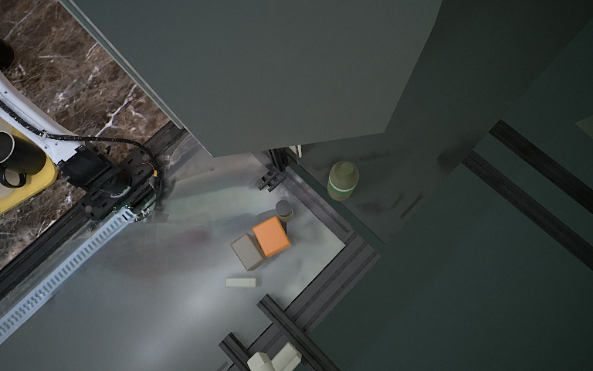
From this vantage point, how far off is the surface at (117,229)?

The picture puts the surface at (117,229) at a depth of 81.9cm.

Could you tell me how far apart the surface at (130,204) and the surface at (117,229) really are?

The vector from the surface at (130,204) to the surface at (117,229) has a length of 6.5cm.

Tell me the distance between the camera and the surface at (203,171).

The surface at (203,171) lies at roughly 84.4cm from the camera.

